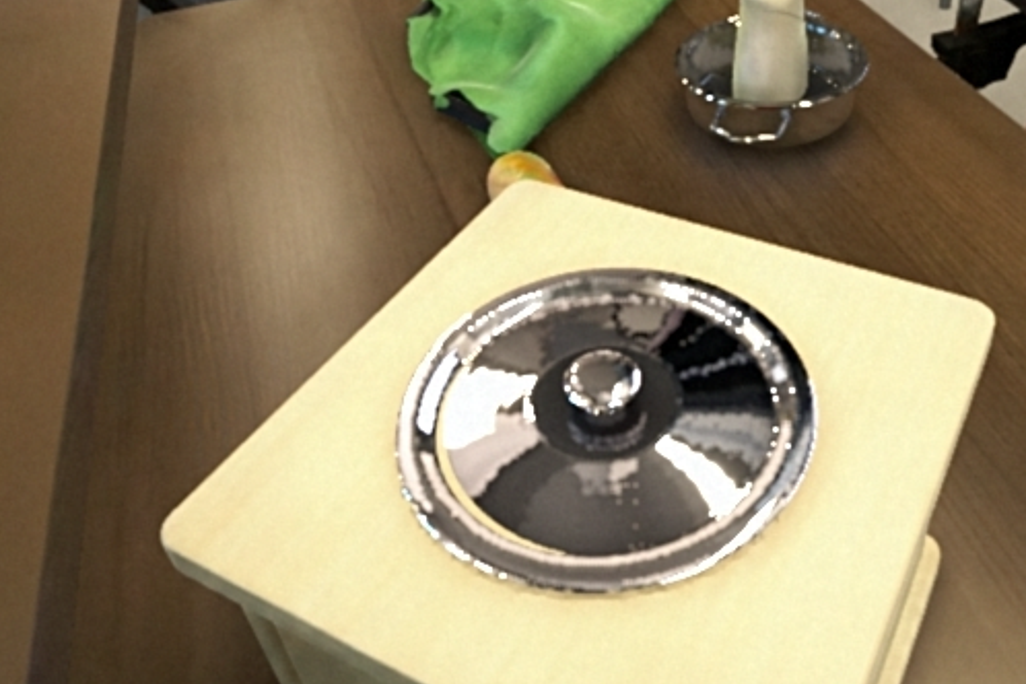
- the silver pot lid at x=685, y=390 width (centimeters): 9.7
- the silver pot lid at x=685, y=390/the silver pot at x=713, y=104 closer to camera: silver pot lid
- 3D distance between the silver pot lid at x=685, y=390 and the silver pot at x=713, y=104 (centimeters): 29.5
